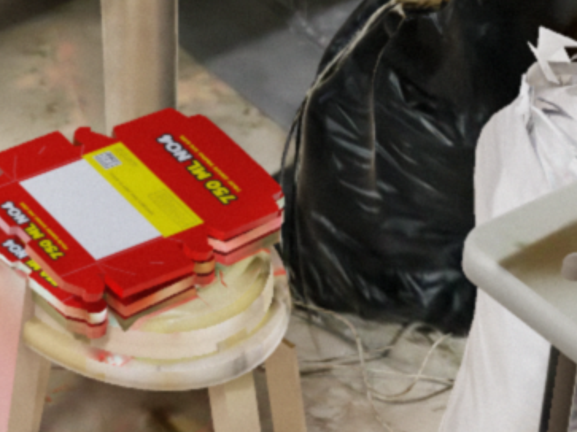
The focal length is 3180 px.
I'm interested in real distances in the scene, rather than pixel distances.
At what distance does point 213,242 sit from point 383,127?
0.42 meters

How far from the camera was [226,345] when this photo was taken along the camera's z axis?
3.48 metres

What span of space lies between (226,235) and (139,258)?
11.6cm

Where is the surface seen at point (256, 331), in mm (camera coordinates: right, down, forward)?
(-35, 127, 3511)

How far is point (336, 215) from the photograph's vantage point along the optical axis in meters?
4.02

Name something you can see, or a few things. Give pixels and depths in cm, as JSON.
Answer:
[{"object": "beige stool", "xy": [207, 347], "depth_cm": 346.6}]

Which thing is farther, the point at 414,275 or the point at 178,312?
the point at 414,275

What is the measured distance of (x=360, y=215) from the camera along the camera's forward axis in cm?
399.5

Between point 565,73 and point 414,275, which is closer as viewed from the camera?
point 565,73

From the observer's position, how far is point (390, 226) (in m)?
3.96

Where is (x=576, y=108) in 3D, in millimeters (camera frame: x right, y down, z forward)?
(320, -119, 3538)

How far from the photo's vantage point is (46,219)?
344.4 centimetres

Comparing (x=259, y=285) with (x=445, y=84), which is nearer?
(x=259, y=285)

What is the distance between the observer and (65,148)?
354.4 cm

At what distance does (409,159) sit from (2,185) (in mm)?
618

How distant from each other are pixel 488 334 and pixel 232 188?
13.14 inches

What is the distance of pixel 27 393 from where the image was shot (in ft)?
11.64

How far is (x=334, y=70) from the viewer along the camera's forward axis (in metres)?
4.04
